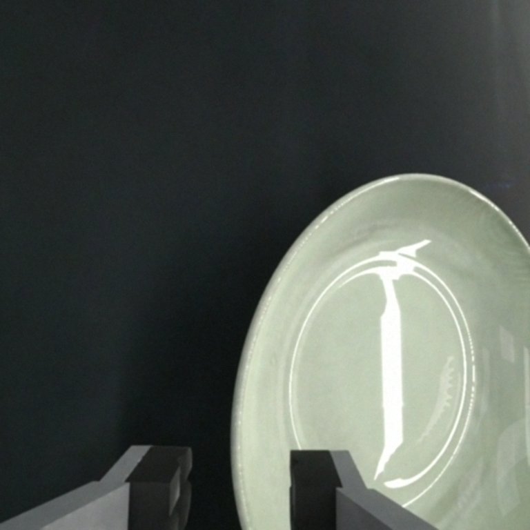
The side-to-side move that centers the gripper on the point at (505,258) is 5.6 inches to the right.
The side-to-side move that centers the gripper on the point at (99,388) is 2.1 inches to the left.
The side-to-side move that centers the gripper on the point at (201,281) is 0.8 inches to the left.
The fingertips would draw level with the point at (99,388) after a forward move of 1.1 inches.
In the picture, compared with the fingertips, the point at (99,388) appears higher.
